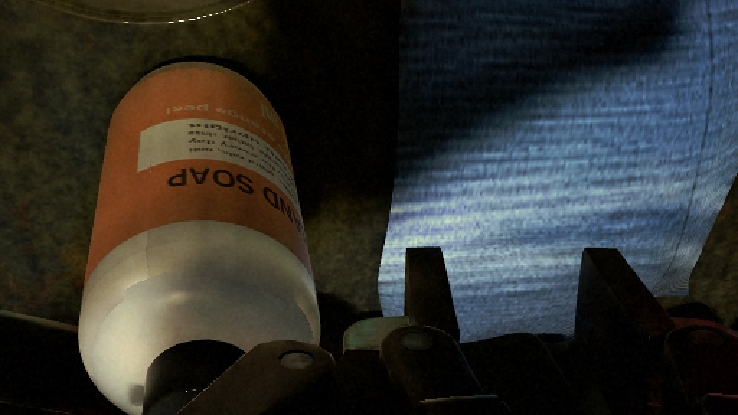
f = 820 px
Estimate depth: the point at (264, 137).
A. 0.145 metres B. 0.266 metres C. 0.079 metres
B
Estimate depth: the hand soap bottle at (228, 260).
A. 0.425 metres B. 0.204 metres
B
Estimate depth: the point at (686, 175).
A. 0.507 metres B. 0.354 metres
B
